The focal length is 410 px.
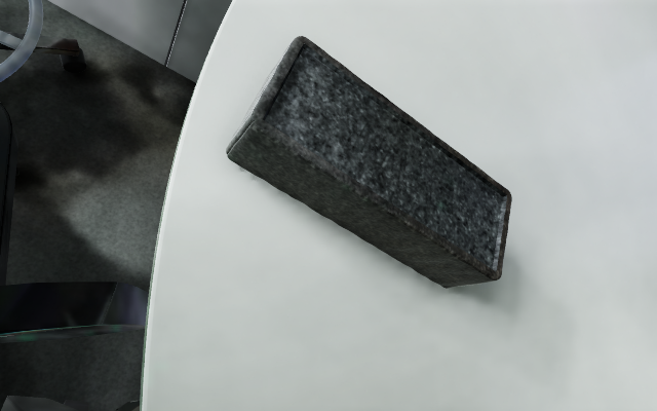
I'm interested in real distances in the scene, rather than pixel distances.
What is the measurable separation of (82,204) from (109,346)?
0.38m

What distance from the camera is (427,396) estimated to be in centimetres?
18.1

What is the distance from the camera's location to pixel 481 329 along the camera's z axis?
208mm

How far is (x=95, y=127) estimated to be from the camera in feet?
3.83

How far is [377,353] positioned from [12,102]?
128.8 centimetres

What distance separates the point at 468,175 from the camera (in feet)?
0.62

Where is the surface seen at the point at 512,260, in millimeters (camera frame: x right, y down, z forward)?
(105, 31, 235)

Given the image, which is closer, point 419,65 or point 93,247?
point 419,65

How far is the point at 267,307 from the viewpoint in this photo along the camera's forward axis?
15.6 centimetres

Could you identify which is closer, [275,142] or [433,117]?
[275,142]

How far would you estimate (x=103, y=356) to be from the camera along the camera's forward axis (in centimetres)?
102.7

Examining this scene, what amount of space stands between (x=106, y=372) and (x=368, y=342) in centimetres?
107.9

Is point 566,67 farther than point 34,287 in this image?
Yes

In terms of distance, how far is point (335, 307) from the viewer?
0.17m

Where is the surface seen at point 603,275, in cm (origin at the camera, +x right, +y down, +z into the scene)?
(18.5, 4.7, 27.7)

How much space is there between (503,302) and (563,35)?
25.6 centimetres

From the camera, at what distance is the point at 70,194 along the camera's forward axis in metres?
1.09
